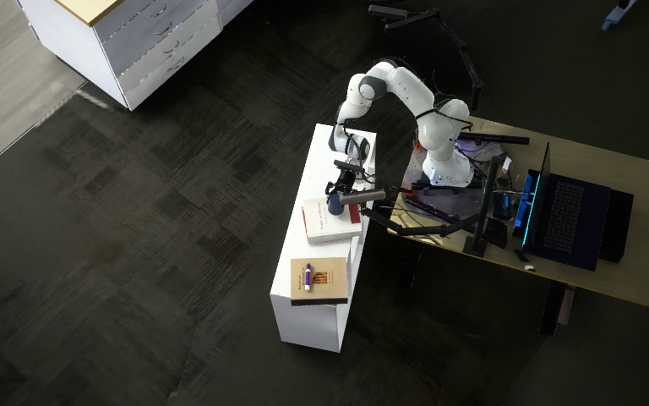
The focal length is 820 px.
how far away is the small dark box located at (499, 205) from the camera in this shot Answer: Relative to the camera, the small dark box located at (499, 205) sits at a depth of 3.51 metres.
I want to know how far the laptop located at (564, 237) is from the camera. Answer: From the look of it, the laptop located at (564, 237) is 3.35 metres from the camera.
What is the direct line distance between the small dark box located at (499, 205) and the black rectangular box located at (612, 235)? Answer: The Euclidean distance from the small dark box located at (499, 205) to the black rectangular box located at (612, 235) measures 0.47 metres.
